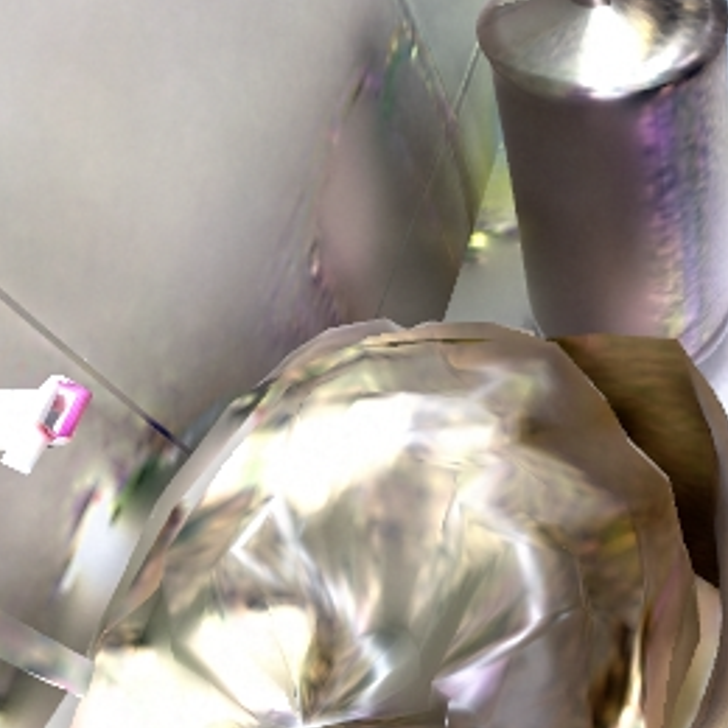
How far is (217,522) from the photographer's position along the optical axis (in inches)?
7.44

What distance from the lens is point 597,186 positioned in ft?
0.93

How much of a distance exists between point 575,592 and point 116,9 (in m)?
0.19

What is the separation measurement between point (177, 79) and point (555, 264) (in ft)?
0.63

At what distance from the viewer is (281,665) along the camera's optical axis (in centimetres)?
15.7

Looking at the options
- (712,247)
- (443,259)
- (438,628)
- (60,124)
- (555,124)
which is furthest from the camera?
(443,259)

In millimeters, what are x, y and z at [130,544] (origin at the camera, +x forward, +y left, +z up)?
(236, 75, -59)

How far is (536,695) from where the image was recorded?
0.15 m

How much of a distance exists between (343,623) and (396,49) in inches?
11.08

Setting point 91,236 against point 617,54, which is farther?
point 617,54

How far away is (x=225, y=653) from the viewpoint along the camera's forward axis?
164 mm

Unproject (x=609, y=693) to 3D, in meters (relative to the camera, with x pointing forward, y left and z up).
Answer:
(0.150, -0.054, -0.070)

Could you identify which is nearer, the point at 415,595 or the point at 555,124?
the point at 415,595

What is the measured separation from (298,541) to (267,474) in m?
0.02

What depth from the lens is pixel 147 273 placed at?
0.23 m

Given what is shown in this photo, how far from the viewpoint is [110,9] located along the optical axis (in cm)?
19.2

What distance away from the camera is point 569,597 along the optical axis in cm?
15.1
